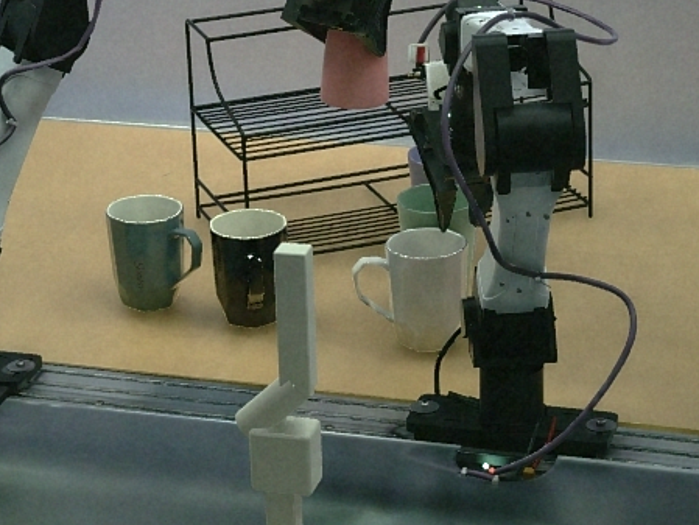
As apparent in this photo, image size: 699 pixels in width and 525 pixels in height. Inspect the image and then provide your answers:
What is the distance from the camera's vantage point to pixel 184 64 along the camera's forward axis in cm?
335.6

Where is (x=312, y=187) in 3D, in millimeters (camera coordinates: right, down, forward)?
(-46, -91, 3133)

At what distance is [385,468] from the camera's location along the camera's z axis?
244.4 centimetres

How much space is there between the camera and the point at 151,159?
10.633 ft

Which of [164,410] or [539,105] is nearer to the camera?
[539,105]

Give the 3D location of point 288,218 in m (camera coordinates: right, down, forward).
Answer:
(-0.072, -0.052, 3.041)

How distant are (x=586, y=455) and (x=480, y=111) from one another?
396 mm

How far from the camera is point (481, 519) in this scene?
2.345m

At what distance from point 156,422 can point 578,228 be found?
26.22 inches

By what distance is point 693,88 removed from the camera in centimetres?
316.1

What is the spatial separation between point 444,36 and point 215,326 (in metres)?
0.468

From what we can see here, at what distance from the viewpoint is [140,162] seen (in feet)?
10.602

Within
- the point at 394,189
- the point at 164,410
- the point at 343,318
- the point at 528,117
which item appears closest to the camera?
the point at 528,117

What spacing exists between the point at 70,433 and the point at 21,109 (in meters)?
0.336

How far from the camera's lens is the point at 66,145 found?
3.298 m

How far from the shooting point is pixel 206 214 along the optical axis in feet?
9.885

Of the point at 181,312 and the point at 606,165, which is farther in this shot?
the point at 606,165
